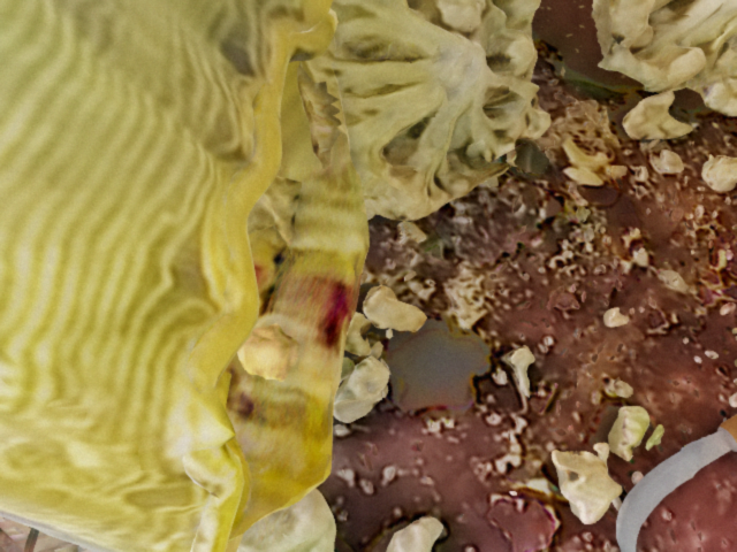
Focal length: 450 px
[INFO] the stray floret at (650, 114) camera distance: 34.8 cm
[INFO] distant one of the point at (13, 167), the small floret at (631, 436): the small floret at (631, 436)
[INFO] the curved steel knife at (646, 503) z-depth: 25.8 cm
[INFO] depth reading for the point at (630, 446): 26.3 cm
